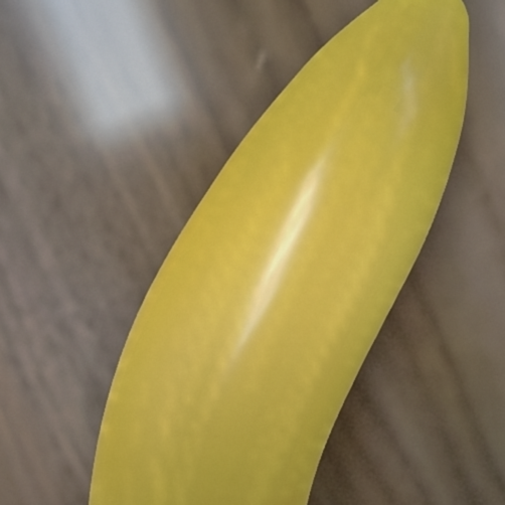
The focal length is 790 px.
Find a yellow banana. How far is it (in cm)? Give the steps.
Location: (201, 439)
Edges: (171, 249), (380, 329)
Span in pixels = √((380 − 171)² + (329 − 249)²) = 224 px
Real span ≈ 3.2 cm
Depth = focal length × real span / span in pixels = 790 × 3.2 / 224 = 11.3 cm
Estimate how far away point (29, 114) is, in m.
0.14
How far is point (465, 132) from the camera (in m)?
0.14
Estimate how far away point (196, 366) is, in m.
0.11
